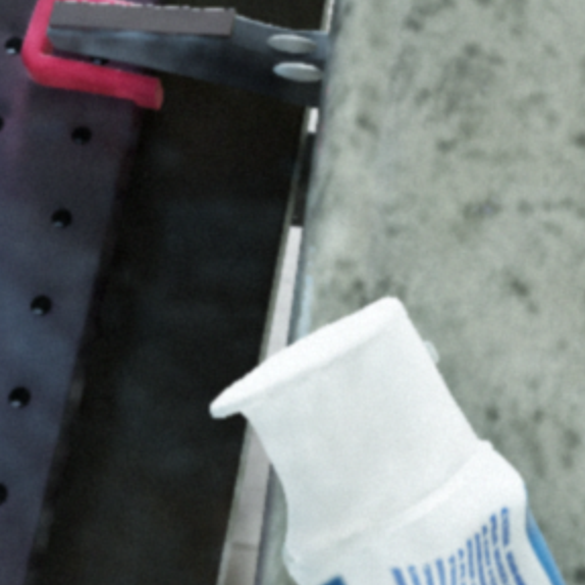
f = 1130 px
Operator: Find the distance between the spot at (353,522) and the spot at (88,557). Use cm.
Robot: 15.8 cm
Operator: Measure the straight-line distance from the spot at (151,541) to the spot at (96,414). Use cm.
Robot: 3.7 cm
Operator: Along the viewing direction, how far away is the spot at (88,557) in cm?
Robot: 29.1 cm
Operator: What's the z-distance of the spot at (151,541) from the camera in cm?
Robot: 29.2 cm
